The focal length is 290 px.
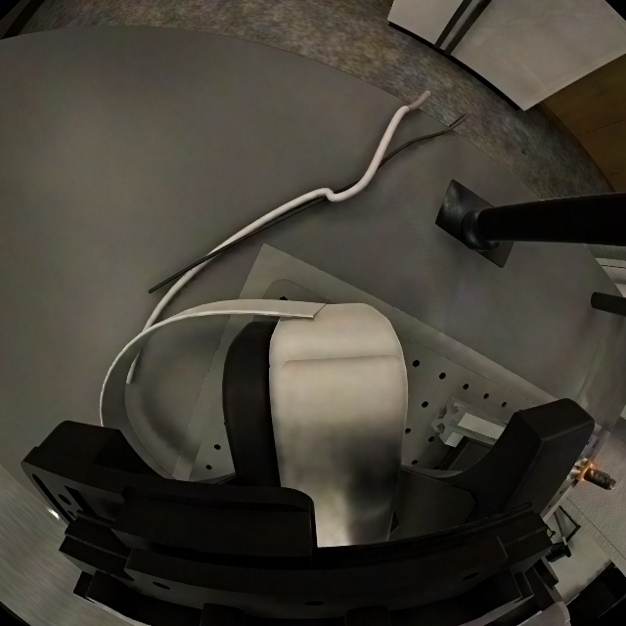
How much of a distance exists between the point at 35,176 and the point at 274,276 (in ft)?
0.851

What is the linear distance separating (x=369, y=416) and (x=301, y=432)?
0.025 metres

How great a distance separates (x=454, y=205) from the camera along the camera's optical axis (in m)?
0.187

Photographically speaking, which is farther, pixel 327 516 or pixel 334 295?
pixel 334 295

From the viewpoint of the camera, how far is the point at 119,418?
0.612ft

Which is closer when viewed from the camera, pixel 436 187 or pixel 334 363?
pixel 334 363

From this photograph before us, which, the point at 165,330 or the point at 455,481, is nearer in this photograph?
the point at 455,481

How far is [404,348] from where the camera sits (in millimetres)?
194

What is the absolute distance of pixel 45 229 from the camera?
17.9 centimetres

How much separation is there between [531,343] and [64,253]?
1.361ft

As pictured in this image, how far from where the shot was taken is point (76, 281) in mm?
190

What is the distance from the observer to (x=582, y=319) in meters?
0.210

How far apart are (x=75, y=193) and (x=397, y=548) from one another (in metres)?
0.288

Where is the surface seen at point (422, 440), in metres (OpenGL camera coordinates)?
(0.087, -0.102, -0.210)

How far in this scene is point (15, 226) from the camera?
17.6 centimetres

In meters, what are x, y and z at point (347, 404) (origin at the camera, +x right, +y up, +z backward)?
(0.012, -0.032, -0.101)

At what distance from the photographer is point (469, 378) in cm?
20.1
